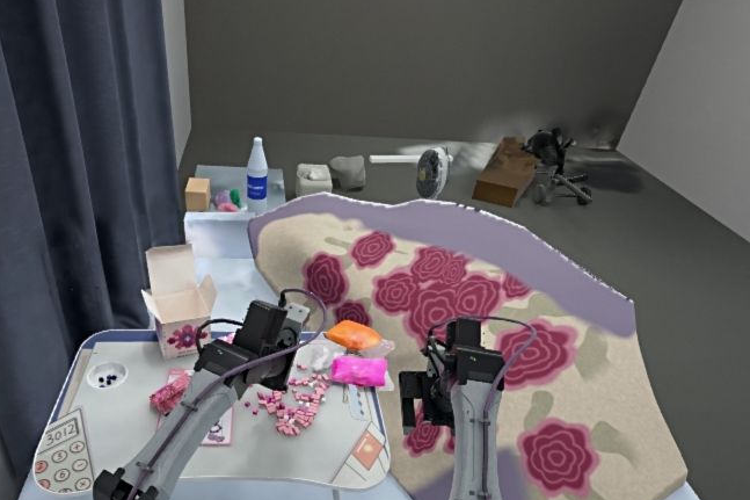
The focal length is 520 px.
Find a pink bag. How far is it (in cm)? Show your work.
Location: (349, 368)
Endpoints: (331, 371), (388, 375)
Size in pixels = √((388 − 331)² + (375 − 371)²) = 57 px
Real size ≈ 12.1 cm
Distance = focal length × real size ÷ size in pixels = 520 × 12.1 ÷ 57 = 110.4 cm
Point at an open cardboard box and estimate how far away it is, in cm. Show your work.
Location: (180, 337)
Endpoints: (148, 310), (215, 287)
Size in pixels = √((215 − 148)² + (310 − 287)²) = 71 px
Real size ≈ 15.2 cm
Distance = focal length × real size ÷ size in pixels = 520 × 15.2 ÷ 71 = 111.3 cm
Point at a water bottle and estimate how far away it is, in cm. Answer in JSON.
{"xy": [259, 178], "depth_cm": 192.4}
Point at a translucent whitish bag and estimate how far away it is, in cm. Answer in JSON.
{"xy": [321, 359], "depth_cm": 111.3}
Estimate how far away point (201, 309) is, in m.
1.15
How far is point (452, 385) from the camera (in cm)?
75.7
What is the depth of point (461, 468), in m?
0.68
